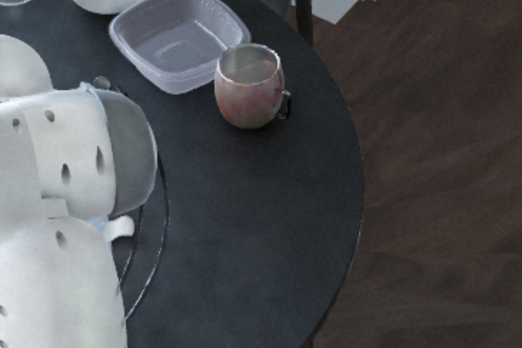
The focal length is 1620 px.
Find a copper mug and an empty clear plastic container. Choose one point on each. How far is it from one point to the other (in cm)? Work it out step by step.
Copper mug: pixel (239, 85), depth ≈ 218.4 cm
Empty clear plastic container: pixel (170, 33), depth ≈ 239.4 cm
Gap in the image plane ≈ 13.9 cm
Depth gap = 239.4 − 218.4 = 21.0 cm
Distance = √(gap in the image plane² + depth gap²) = √(13.9² + 21.0²) = 25.2 cm
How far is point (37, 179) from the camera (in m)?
1.28
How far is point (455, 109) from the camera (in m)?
3.38
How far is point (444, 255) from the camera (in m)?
3.10
